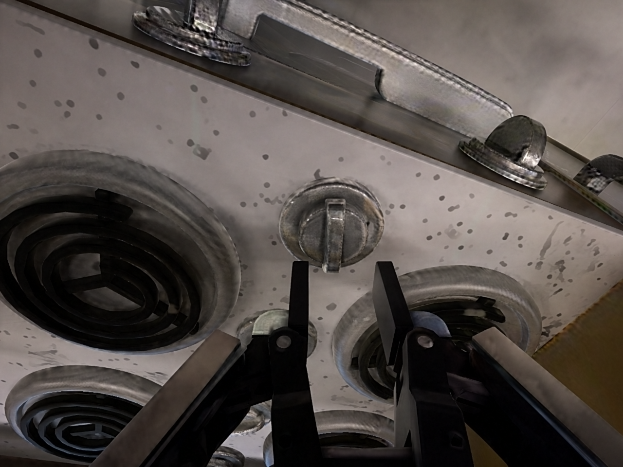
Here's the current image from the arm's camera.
The lateral offset of the oven knob at (192, 21) from the gripper fingertips is 6.6 cm left.
Straight-line range from the fingertips to the stove knob at (336, 225): 2.2 cm.
Along the tool axis, the spot at (347, 205) sits beyond the tool tip by 2.8 cm.
With the gripper as reference, the spot at (20, 225) sits to the left.
Compared with the fingertips, the spot at (347, 205) sits off to the side by 0.4 cm right.
The arm's lateral step to align the jaws with the spot at (206, 232) is 6.4 cm left.
